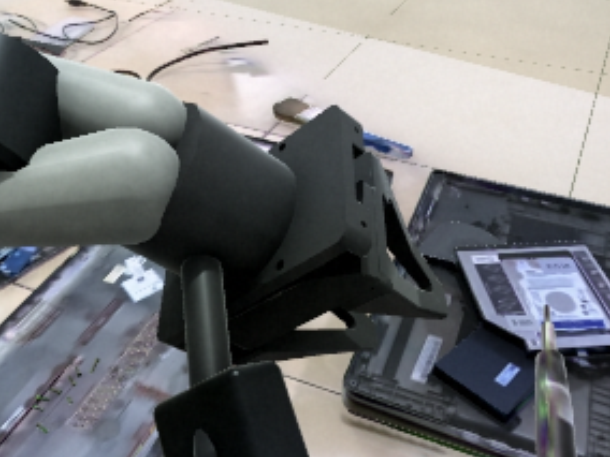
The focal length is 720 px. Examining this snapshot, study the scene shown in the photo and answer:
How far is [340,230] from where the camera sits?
234 mm

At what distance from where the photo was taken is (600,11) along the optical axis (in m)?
1.39

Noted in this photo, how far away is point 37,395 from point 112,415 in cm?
6.7

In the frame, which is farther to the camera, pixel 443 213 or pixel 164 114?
pixel 443 213

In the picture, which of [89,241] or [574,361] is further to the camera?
[574,361]

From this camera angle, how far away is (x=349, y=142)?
260 millimetres

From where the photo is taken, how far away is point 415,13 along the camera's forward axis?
1377 millimetres

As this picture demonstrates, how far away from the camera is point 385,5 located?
1.42 metres

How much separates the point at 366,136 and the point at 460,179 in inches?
7.13

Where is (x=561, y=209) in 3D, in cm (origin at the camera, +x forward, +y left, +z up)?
(78.8, -27.9, 2.1)

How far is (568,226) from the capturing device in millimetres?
764

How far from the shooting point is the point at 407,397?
576 millimetres

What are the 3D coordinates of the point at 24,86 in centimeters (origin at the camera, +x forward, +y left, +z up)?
(22.6, 9.0, 4.5)

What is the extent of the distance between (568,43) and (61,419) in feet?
3.44

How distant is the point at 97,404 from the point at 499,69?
0.85m

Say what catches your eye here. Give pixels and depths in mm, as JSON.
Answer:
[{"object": "hard drive caddy", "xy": [510, 288], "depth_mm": 646}, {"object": "small black drive", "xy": [499, 393], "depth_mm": 566}]

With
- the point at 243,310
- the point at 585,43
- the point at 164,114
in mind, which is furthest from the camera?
the point at 585,43

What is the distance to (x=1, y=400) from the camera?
1.959 feet
